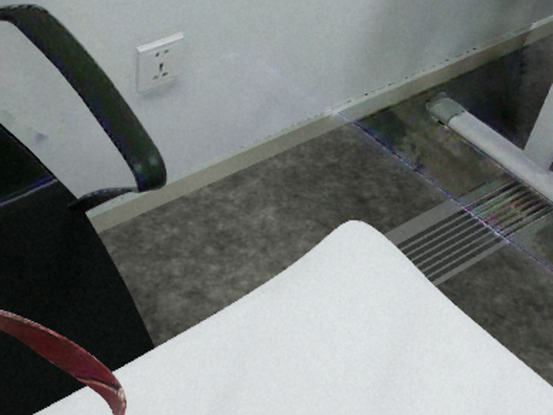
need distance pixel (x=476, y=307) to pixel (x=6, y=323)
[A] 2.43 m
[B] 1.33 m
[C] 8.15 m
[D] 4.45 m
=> B
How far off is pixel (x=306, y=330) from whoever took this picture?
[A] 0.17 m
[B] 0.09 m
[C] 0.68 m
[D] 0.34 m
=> C
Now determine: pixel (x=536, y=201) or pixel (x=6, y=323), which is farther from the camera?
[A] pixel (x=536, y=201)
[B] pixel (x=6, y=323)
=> A
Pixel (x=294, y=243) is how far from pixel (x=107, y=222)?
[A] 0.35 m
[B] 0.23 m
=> A
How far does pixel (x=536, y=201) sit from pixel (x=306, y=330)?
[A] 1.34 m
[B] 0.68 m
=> A
